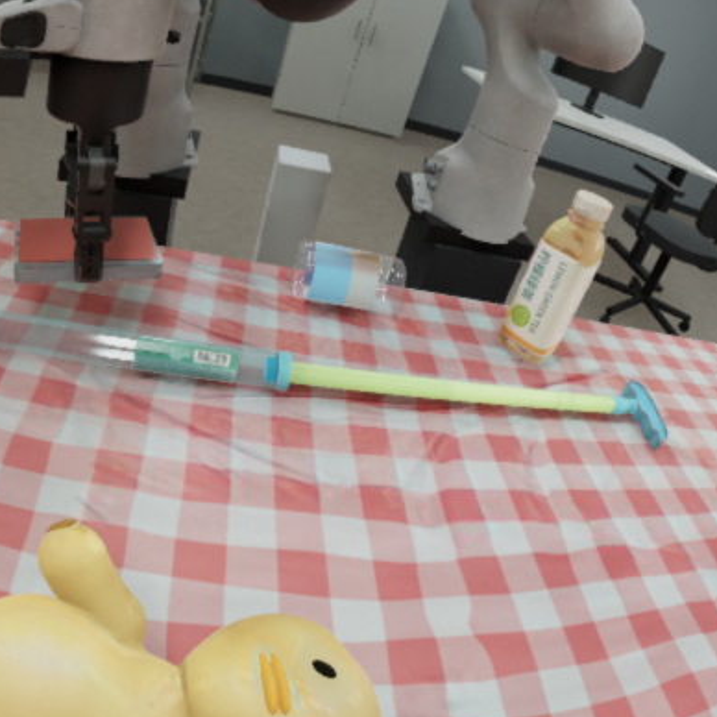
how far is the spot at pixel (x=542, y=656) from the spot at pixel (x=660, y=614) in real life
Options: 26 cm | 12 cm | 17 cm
12 cm
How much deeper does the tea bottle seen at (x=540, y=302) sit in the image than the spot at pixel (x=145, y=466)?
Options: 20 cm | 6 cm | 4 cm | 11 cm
20 cm
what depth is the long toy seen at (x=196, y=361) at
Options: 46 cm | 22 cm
46 cm
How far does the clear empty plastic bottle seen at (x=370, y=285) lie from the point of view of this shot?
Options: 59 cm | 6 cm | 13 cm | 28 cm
59 cm
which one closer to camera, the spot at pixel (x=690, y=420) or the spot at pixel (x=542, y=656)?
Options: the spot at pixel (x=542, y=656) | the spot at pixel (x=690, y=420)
the spot at pixel (x=542, y=656)
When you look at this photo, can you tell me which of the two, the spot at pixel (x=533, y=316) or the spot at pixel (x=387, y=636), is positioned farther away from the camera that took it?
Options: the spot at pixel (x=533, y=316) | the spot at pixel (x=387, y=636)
the spot at pixel (x=533, y=316)
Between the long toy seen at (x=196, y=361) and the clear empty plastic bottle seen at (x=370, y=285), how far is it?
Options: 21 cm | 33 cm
21 cm
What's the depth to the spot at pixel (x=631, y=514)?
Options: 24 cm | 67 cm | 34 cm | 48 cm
48 cm
